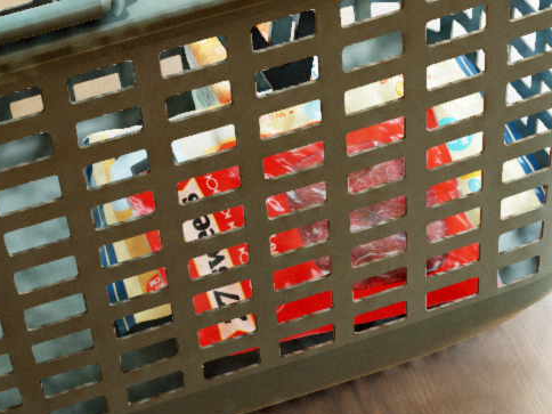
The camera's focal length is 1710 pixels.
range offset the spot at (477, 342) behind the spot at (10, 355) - 13 centimeters.
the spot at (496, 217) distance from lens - 76 centimeters.
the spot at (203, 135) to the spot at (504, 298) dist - 18 centimeters.
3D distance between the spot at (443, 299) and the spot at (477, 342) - 5 centimeters.
